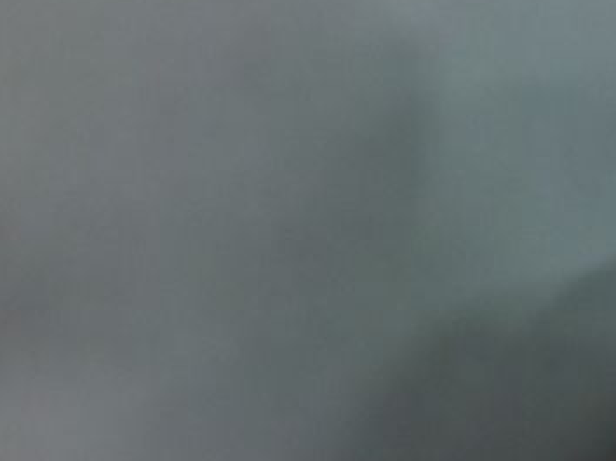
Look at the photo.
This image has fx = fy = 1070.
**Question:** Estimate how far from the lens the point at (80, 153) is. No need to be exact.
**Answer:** About 23 centimetres from the camera.

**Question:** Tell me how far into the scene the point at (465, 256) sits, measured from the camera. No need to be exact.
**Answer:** I'd estimate 25 centimetres.

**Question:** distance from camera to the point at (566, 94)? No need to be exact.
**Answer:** It's about 25 centimetres away.

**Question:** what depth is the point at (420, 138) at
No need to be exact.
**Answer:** Its depth is about 24 centimetres.

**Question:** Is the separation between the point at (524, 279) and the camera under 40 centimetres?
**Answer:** Yes

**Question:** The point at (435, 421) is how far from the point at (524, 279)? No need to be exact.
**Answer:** Best guess: 4 centimetres.

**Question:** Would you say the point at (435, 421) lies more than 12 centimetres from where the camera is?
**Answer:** Yes

